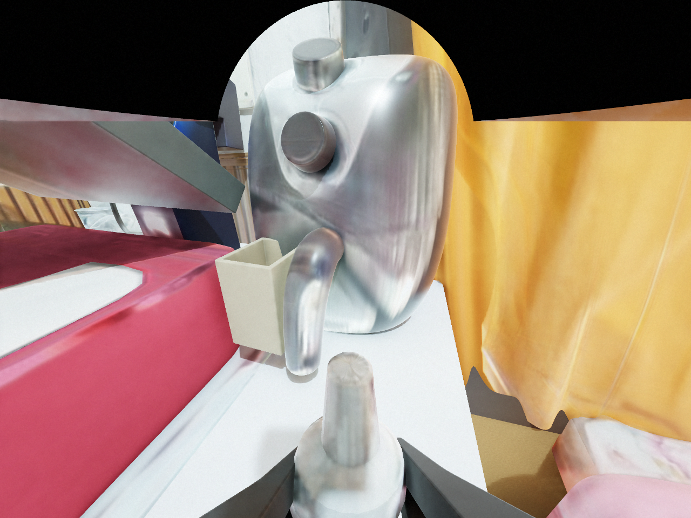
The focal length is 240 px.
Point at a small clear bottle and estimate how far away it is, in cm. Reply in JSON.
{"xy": [367, 470], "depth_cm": 6.7}
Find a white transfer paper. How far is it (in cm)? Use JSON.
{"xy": [89, 291], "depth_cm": 20.6}
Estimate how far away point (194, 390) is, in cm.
23.4
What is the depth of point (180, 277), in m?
0.228
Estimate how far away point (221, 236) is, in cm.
46.1
